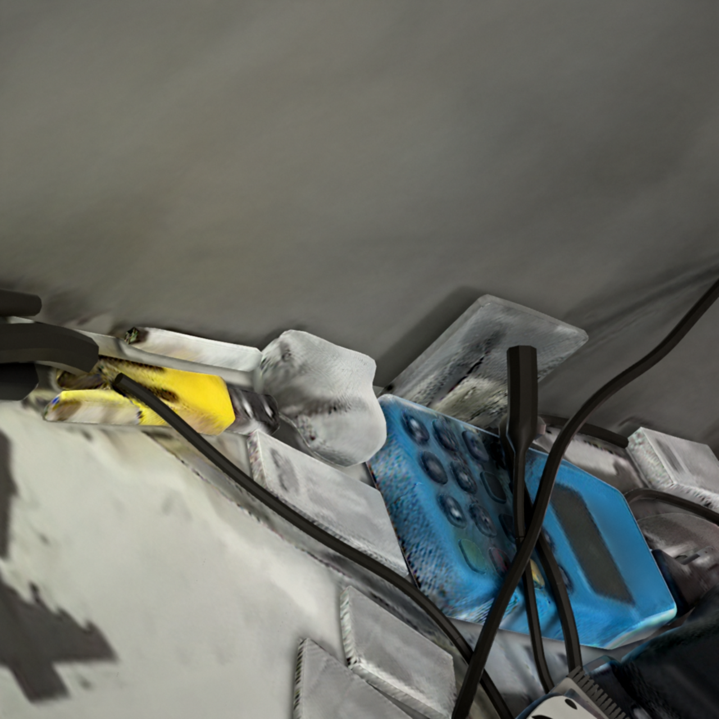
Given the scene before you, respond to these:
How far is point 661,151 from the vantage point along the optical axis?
671 millimetres

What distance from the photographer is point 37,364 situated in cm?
58.5

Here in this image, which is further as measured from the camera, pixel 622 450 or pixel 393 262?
pixel 622 450

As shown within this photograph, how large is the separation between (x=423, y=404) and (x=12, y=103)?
8.22 inches

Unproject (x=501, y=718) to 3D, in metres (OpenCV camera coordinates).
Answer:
(0.034, 0.087, 0.628)

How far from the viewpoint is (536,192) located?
658 mm

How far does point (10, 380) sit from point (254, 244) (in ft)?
0.27

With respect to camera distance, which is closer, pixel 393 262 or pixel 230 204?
pixel 230 204

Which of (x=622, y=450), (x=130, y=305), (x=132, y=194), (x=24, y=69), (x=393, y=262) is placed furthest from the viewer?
(x=622, y=450)

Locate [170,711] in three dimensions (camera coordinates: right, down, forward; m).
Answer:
(-0.039, 0.073, 0.535)

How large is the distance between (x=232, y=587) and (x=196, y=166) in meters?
0.10

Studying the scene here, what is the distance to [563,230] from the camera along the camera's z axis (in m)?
0.68

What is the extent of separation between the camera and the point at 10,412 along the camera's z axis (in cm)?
56.4

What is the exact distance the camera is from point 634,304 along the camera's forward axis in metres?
0.74

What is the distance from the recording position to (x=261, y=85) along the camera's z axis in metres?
0.56

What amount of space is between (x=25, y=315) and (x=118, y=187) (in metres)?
0.04

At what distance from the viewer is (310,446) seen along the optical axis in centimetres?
65.2
